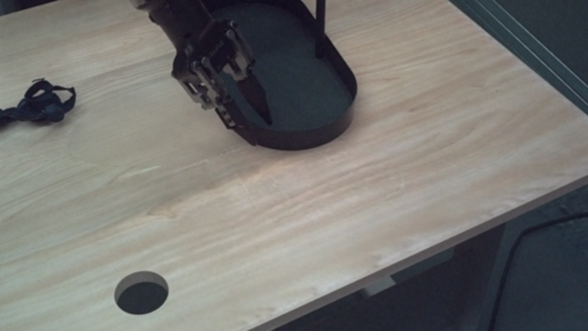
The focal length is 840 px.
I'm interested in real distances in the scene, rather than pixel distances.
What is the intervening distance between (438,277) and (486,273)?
0.077 m

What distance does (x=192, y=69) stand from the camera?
83.8 cm

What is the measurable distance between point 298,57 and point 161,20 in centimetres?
25.3

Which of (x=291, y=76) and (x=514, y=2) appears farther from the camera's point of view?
(x=514, y=2)

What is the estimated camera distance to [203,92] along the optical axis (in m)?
0.878

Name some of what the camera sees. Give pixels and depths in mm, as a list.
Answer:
- dark blue bow tie (45, 104): 956 mm

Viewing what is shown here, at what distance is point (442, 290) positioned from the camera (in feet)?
3.939

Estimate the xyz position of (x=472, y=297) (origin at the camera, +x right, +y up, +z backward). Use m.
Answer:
(0.261, -0.194, -1.227)

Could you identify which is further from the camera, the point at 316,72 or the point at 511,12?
the point at 511,12

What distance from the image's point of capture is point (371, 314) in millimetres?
1139

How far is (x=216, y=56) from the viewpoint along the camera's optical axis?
0.869 m

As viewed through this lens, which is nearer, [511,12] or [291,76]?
[291,76]

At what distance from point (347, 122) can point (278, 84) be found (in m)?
0.112

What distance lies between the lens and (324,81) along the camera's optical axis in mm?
1015

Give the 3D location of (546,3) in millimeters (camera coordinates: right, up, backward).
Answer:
(682, 437, -2261)

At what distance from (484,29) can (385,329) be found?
1203 mm

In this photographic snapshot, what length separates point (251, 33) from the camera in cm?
108.4

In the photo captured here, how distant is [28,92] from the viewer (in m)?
0.961
